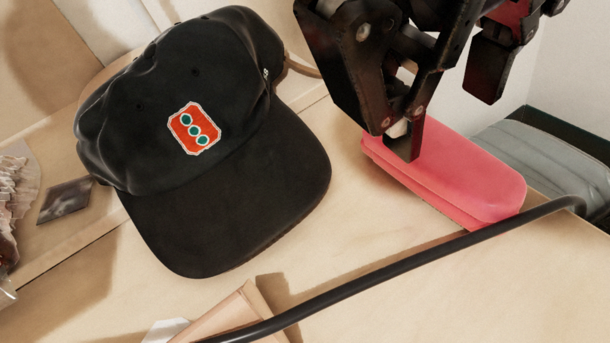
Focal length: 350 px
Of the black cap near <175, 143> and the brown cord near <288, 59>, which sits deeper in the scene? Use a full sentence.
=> In terms of distance to the camera, between the black cap near <175, 143> and the brown cord near <288, 59> the larger belongs to the brown cord.
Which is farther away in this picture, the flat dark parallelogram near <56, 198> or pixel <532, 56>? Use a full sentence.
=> In this photo, of the flat dark parallelogram near <56, 198> and pixel <532, 56>, the more distant one is pixel <532, 56>.
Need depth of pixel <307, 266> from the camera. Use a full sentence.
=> The z-distance from the camera to pixel <307, 266> is 23.7 cm.
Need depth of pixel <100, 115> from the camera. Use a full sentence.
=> Pixel <100, 115> has a depth from the camera of 25.8 cm.
